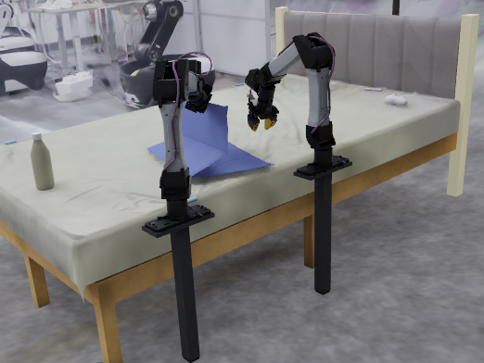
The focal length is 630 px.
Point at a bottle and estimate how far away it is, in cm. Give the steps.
Position in the image: (39, 170)
Edge pixels: (36, 131), (46, 190)
Size in the image = √((46 − 36)² + (190 − 131)²) = 60 px
Physical size ≈ 20.8 cm
Depth = focal length × physical size / size in the image = 630 × 20.8 / 60 = 218.4 cm
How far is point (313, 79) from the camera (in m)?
2.084
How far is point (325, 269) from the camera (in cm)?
233.6
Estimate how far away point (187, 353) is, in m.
2.034
